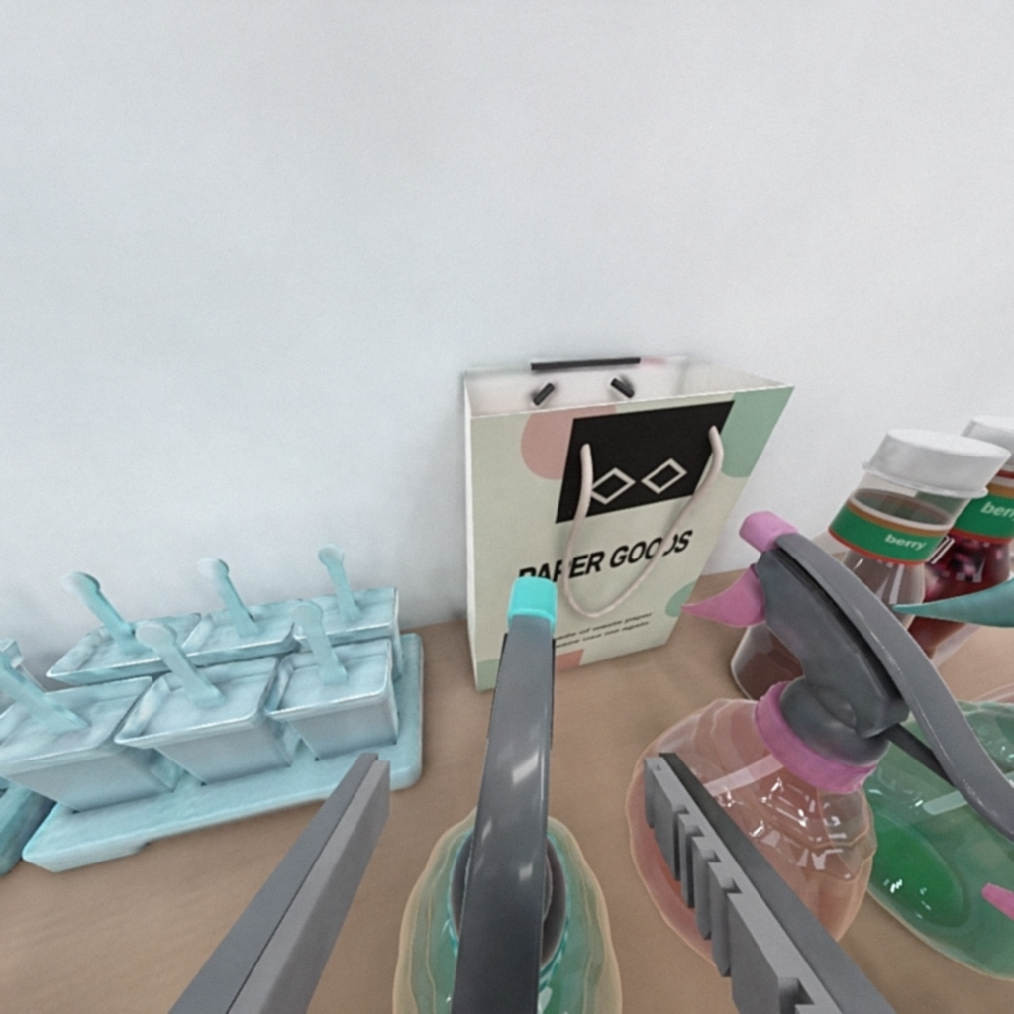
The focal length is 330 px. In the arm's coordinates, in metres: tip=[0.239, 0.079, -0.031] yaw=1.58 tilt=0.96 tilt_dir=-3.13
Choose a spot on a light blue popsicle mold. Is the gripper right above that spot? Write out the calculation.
Light blue popsicle mold: pixel (73, 849)
Going straight down, the gripper lands at: (516, 823)
Gap right in the image: about -0.228 m
Gap up in the image: about 0.028 m, after correcting for the viewing angle (in raw pixels, the point is below the landing spot)
Image right, in the arm's axes = (cos(yaw), sin(yaw)) = (cos(1.58), sin(1.58)) = (-0.009, 1.000)
Image up, in the arm's axes = (-sin(yaw), cos(yaw)) = (-1.000, -0.009)
Move = gap right * image right + gap up * image up = -0.228 * (-0.009, 1.000) + 0.028 * (-1.000, -0.009) = (-0.026, -0.228) m
Target = tip + move = (0.239, 0.079) + (-0.026, -0.228) = (0.213, -0.149) m
Length of the move = sqrt((-0.026)^2 + (-0.228)^2) = 0.229 m
Lined up (within 0.02 m)? 0.229 >= 0.02, so no
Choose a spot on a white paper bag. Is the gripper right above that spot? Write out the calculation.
White paper bag: pixel (597, 521)
Going straight down, the gripper lands at: (516, 823)
Gap right in the image: about 0.046 m
Gap up in the image: about 0.120 m
Image right, in the arm's axes = (cos(yaw), sin(yaw)) = (cos(1.58), sin(1.58)) = (-0.009, 1.000)
Image up, in the arm's axes = (-sin(yaw), cos(yaw)) = (-1.000, -0.009)
Move = gap right * image right + gap up * image up = 0.046 * (-0.009, 1.000) + 0.120 * (-1.000, -0.009) = (-0.120, 0.045) m
Target = tip + move = (0.239, 0.079) + (-0.120, 0.045) = (0.119, 0.124) m
Length of the move = sqrt((-0.120)^2 + 0.045^2) = 0.128 m
Lined up (within 0.02 m)? 0.128 >= 0.02, so no
